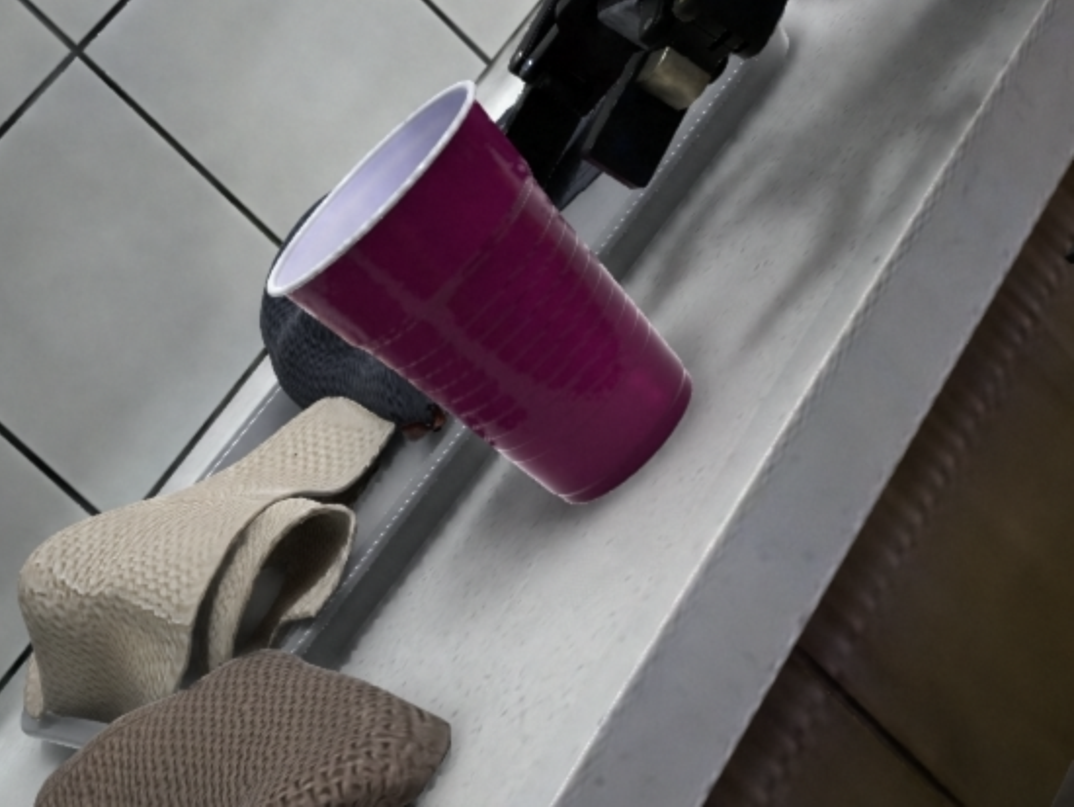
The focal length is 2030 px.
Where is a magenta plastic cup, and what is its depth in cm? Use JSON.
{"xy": [537, 385], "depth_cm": 61.9}
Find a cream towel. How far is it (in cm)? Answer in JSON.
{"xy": [178, 553], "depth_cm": 79.1}
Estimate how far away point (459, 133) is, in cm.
60.7
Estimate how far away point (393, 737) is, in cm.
58.2
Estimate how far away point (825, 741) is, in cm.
59.3
